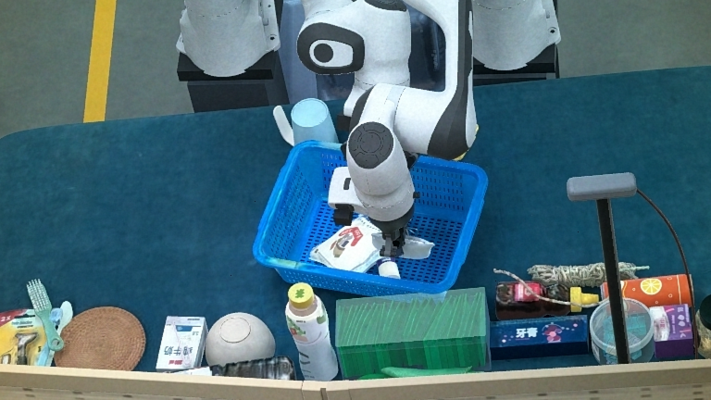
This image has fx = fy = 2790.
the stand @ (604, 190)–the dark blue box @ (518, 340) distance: 3 feet
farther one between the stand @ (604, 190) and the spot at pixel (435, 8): the spot at pixel (435, 8)
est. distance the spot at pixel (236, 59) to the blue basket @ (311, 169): 1 foot
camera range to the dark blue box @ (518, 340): 15 feet
